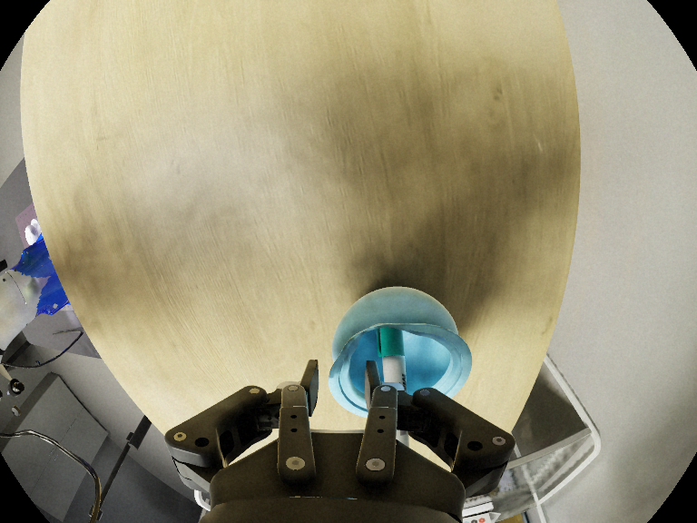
What depth does the camera see point x=211, y=382 at?
(A) 0.139 meters (B) 0.290 meters
B
Camera-to-point x=213, y=158 range?
(A) 0.185 meters (B) 0.120 meters (C) 0.286 meters
A
What is the Euclidean distance between point x=211, y=382 and point x=394, y=15?
(A) 0.201 meters (B) 0.416 meters (C) 0.097 meters
B
how far away is point x=513, y=366 from the camera in this shot
(A) 0.135 meters (B) 0.066 meters (C) 0.561 meters (D) 0.275 meters
D
